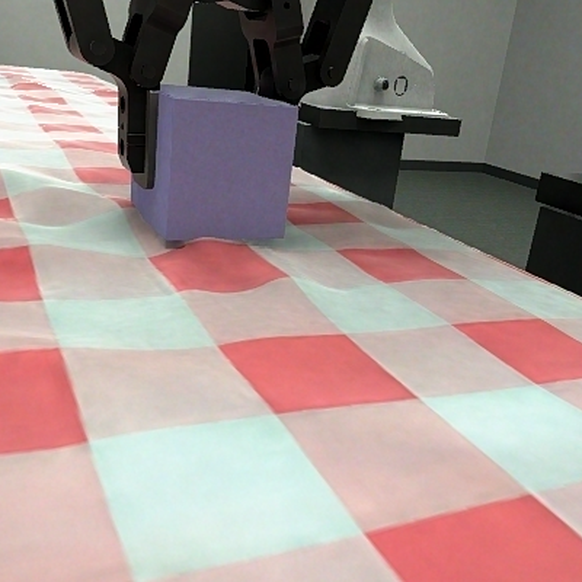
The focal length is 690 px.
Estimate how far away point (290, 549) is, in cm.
11.9
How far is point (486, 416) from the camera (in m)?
0.17
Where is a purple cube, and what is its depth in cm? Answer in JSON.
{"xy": [216, 131], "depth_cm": 25.4}
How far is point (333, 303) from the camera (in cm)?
23.2
